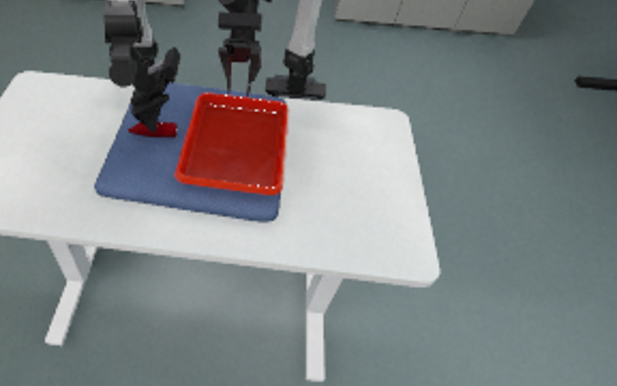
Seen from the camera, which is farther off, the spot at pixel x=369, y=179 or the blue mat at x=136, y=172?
The spot at pixel x=369, y=179.
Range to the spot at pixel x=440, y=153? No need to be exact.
2.5 meters.
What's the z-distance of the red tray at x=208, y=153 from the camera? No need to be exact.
1.1 meters.
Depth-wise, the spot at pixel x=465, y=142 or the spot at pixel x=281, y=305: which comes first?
The spot at pixel x=281, y=305.
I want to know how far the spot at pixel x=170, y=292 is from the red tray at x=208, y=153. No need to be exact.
0.8 meters.
